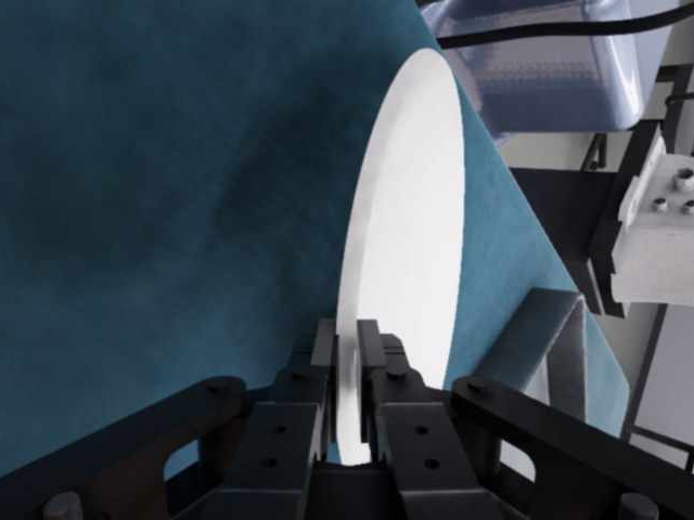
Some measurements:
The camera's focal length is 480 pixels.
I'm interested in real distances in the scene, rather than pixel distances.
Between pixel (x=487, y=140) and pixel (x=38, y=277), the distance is 28.6 cm.
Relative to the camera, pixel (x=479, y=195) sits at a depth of 34.2 cm.
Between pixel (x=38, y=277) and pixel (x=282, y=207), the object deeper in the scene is pixel (x=282, y=207).
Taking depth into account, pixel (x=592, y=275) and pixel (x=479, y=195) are 34.1 cm apart.
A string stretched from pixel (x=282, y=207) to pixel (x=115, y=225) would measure 7.2 cm.
